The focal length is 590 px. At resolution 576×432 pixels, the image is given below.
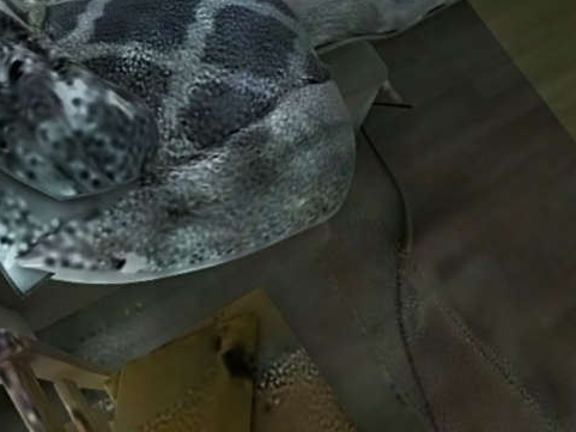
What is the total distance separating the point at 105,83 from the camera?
47.6 cm

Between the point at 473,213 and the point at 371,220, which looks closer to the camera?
the point at 371,220

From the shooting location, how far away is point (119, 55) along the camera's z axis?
531mm

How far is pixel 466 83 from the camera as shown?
1746 mm

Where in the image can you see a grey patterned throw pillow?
(230, 134)

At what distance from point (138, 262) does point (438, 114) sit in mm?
1332

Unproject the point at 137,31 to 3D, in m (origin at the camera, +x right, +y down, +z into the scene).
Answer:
(-0.140, -0.171, 0.546)

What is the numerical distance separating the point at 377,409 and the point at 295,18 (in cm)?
92.2

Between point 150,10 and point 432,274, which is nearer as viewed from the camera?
point 150,10

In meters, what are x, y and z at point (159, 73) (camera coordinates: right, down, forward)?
(-0.117, -0.130, 0.537)

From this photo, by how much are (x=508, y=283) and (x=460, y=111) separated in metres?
0.498

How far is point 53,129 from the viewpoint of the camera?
1.438ft

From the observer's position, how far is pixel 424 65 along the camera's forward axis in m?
1.715

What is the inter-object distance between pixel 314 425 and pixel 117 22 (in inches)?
23.81

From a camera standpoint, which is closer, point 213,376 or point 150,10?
point 150,10

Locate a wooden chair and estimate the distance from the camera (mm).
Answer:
(243, 391), 822 mm

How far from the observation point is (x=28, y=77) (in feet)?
1.483

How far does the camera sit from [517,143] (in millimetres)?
1725

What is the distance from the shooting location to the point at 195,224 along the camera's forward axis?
52.2 cm
